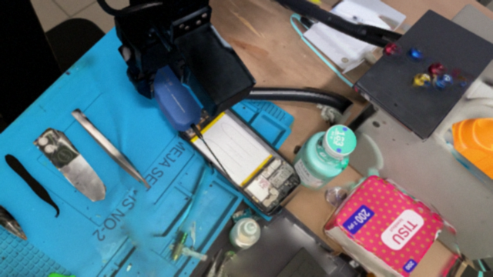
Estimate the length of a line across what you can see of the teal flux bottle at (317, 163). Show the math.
Real size: about 5.6 cm
Edges: (301, 147), (333, 179)
Size in pixels = sqrt((333 - 301)^2 + (179 - 147)^2) = 45 px
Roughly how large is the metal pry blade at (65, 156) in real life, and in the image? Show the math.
Real size: about 12.2 cm
Edges: (43, 132), (104, 198)
Size in pixels = sqrt((104 - 43)^2 + (198 - 132)^2) = 90 px
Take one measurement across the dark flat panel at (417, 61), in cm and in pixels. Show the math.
Real size: about 9.6 cm
Edges: (393, 42), (461, 97)
Size in pixels = sqrt((461 - 393)^2 + (97 - 42)^2) = 87 px
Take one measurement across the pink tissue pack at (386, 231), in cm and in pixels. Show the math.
Real size: about 11.6 cm
Edges: (343, 199), (422, 258)
Size in pixels = sqrt((422 - 343)^2 + (258 - 199)^2) = 99 px
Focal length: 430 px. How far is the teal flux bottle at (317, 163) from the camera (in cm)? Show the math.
Depth = focal length * real size / size in pixels = 430 * 5.6 / 45 = 53.5 cm
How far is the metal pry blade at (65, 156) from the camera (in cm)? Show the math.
Depth = focal length * real size / size in pixels = 430 * 12.2 / 90 = 58.3 cm
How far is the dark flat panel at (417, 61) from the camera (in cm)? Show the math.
Depth = focal length * real size / size in pixels = 430 * 9.6 / 87 = 47.4 cm
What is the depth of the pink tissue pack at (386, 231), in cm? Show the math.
Depth = focal length * real size / size in pixels = 430 * 11.6 / 99 = 50.4 cm
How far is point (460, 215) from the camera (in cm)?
51.5
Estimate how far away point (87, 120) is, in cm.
57.1
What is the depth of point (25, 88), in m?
0.851
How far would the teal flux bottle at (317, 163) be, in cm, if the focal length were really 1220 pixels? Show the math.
Depth = focal length * real size / size in pixels = 1220 * 5.6 / 45 = 151.8 cm
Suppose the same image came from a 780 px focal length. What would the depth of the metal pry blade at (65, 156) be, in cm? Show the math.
Depth = focal length * real size / size in pixels = 780 * 12.2 / 90 = 105.7 cm
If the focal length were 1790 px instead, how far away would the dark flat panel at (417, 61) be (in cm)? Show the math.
Depth = focal length * real size / size in pixels = 1790 * 9.6 / 87 = 197.5 cm
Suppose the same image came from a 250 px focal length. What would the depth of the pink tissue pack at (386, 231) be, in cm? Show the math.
Depth = focal length * real size / size in pixels = 250 * 11.6 / 99 = 29.3 cm
